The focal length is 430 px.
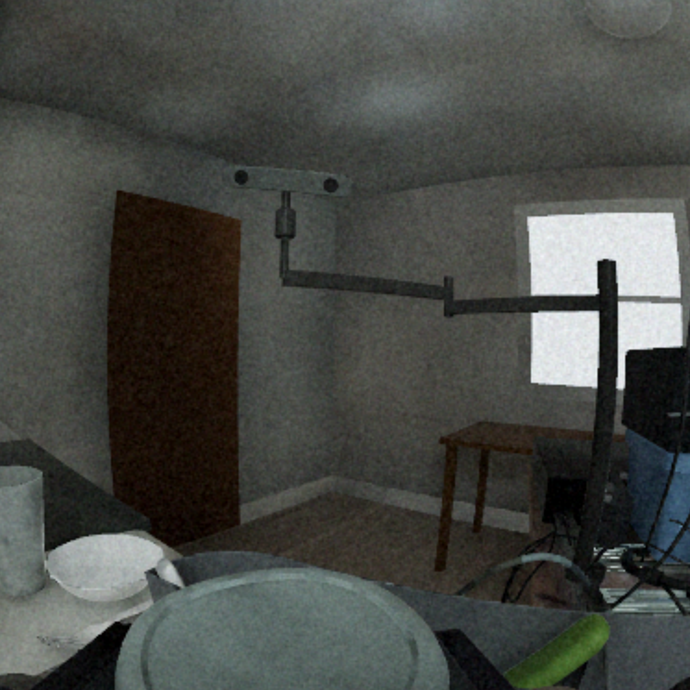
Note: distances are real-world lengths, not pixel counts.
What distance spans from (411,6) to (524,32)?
1.499 ft

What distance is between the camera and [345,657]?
5.6 cm

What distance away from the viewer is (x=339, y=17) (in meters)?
1.317

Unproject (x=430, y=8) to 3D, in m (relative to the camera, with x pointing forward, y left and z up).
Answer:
(1.239, -0.337, 1.251)

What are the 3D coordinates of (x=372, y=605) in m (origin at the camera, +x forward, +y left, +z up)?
(0.071, -0.006, -0.049)

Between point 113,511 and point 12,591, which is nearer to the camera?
point 12,591

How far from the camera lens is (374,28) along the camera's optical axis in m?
1.383

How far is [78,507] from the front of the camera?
1.793 feet

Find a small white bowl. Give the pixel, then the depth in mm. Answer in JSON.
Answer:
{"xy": [102, 568], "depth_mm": 388}

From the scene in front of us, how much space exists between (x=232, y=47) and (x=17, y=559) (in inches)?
73.75

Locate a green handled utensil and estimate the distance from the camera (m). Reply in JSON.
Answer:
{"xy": [563, 650], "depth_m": 0.115}

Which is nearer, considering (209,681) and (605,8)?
(209,681)

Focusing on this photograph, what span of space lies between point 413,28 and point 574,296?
145.7 centimetres

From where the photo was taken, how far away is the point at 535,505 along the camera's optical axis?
2.927ft

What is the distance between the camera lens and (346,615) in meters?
0.068

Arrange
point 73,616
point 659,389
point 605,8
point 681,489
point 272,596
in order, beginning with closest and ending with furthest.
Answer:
point 272,596 → point 73,616 → point 681,489 → point 659,389 → point 605,8

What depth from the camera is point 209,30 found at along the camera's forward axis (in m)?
1.331

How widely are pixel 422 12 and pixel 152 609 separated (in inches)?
71.01

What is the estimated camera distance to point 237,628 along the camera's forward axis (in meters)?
0.062
